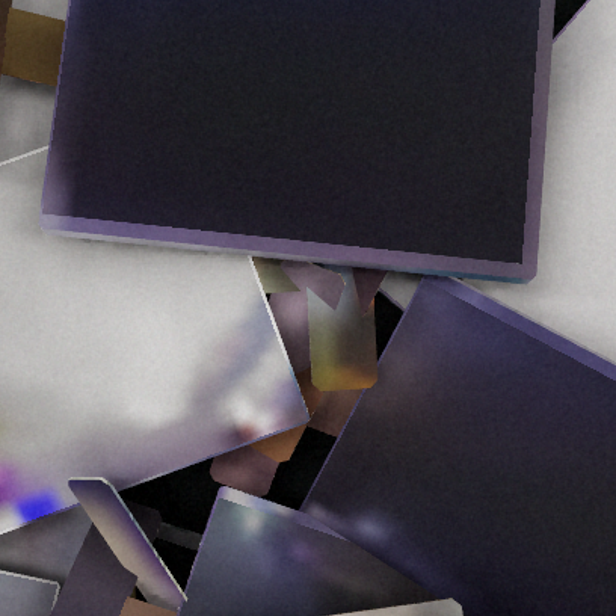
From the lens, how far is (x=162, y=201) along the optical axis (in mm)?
107

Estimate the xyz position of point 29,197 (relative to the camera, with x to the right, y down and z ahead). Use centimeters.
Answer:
(-2.7, -1.1, 11.2)

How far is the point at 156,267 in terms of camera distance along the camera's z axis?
11.3 cm

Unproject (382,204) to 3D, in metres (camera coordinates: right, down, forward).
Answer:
(0.007, -0.010, 0.107)

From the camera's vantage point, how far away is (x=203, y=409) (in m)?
0.115

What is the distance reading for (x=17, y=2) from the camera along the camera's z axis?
124mm

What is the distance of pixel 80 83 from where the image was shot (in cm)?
10.8

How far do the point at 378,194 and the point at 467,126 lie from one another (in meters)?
0.011

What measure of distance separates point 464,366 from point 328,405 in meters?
0.015

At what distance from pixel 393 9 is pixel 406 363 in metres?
0.034

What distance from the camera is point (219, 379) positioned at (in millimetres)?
115

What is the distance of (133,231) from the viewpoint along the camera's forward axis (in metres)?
0.106

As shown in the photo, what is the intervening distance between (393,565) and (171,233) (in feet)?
0.138

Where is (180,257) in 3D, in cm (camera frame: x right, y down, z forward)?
(-1.2, -0.5, 11.3)

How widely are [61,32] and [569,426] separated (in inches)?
2.44

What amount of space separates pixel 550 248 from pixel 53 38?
0.053 metres

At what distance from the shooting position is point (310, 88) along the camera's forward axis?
109 millimetres

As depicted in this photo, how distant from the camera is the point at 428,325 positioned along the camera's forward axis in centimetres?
11.6
